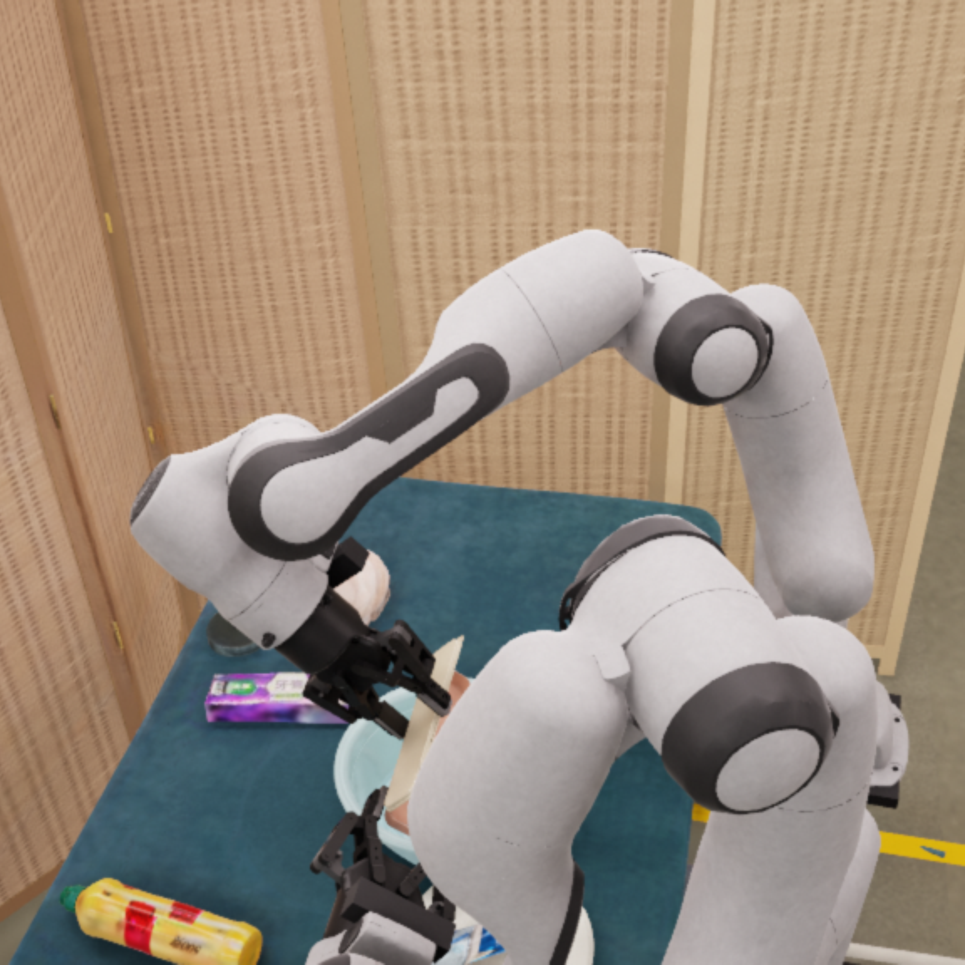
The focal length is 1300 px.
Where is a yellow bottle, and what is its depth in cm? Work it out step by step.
Position in the image: (153, 935)
Edges: (77, 899), (257, 958)
Span in pixels = √((257 − 77)² + (958 − 899)²) = 189 px
Real span ≈ 20.7 cm
Distance from the camera = focal length × real span ÷ span in pixels = 1300 × 20.7 ÷ 189 = 142.4 cm
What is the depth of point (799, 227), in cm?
214.7
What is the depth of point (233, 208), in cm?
219.7
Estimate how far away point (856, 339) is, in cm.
226.2
